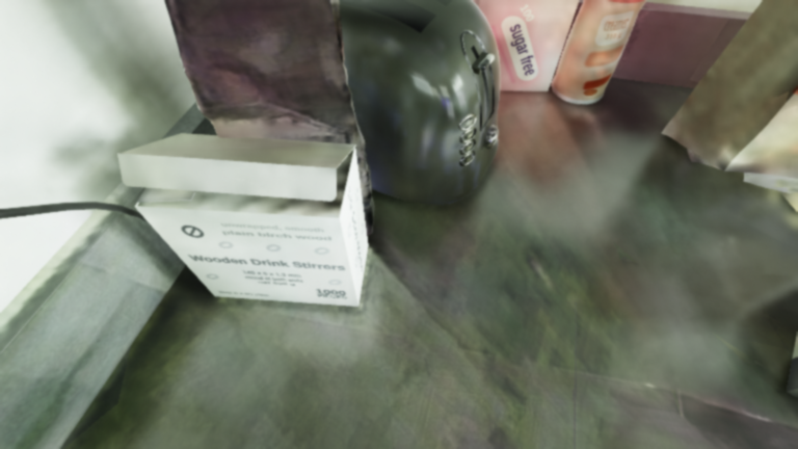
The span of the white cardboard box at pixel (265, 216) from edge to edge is 16.9 cm.
